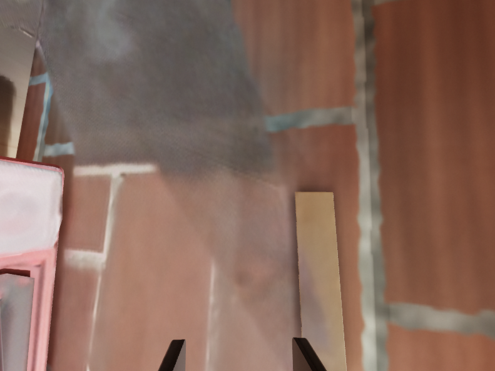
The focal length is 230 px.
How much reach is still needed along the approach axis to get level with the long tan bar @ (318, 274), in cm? Looks like 7.6 centimetres.
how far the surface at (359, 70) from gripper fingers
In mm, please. approx 269 millimetres
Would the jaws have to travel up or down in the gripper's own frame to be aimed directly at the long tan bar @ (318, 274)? You'd move up.
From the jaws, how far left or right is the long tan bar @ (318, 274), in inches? From here, 2.8 inches right.
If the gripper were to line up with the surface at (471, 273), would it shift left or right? Hmm, right.
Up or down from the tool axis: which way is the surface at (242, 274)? Shift up.
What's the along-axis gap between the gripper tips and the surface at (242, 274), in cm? It's 12.0 centimetres.
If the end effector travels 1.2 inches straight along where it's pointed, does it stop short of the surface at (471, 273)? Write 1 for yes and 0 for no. 1
